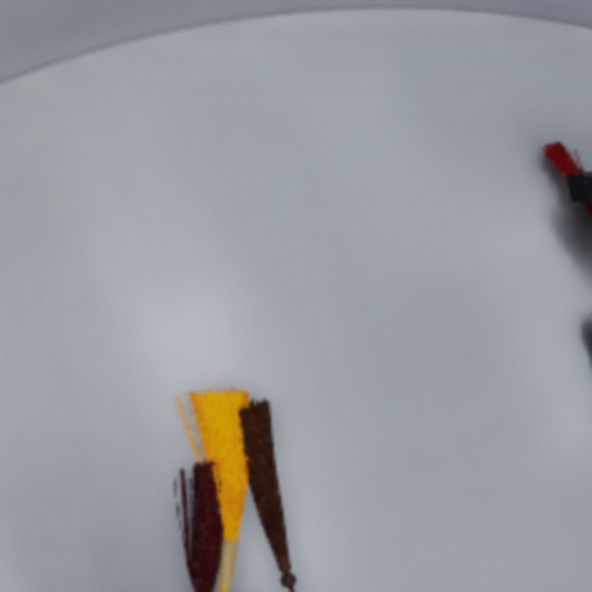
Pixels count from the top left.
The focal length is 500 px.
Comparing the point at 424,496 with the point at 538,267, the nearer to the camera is the point at 424,496.
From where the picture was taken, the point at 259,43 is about 29.4 cm away.
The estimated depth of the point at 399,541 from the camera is 20.1 cm.
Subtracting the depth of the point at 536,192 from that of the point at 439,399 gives -5.9 cm.
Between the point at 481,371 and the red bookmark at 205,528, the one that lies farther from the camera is the point at 481,371.
